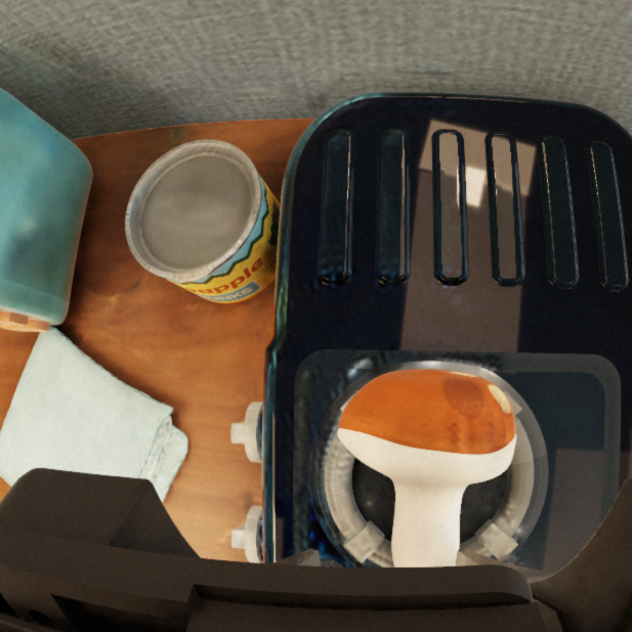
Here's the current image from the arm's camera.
- Is the spot at (185, 197) on the left or right of the gripper as seen in the photo?
= left
- Tell me how much farther the gripper must advance to line up with the spot at (185, 197). (Unit: cm)
= 10.8
- For the tool to point directly at the spot at (185, 197), does it move up or down in the camera picture?
= up
